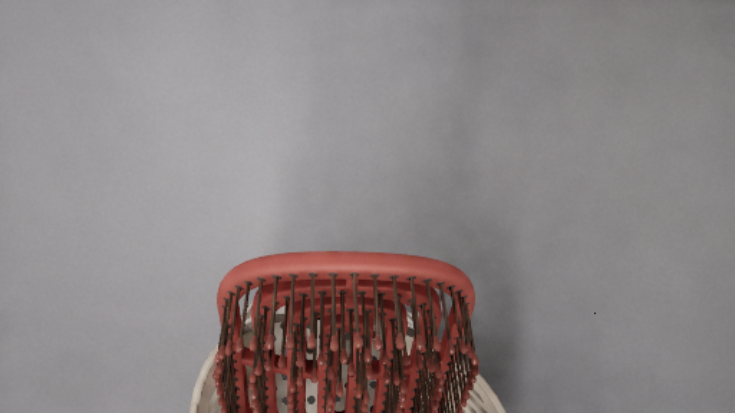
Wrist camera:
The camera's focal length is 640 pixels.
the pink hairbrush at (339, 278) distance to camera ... 0.151 meters.
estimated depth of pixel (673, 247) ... 0.325 meters.
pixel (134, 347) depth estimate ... 0.302 meters.
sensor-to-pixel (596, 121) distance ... 0.319 meters.
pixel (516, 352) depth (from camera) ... 0.319 meters.
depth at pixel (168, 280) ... 0.303 meters.
